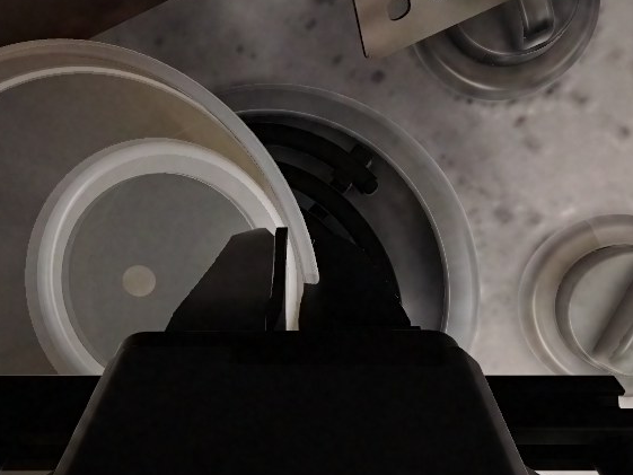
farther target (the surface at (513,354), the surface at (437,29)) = the surface at (513,354)
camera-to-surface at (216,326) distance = 0.07 metres
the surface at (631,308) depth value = 0.12 metres
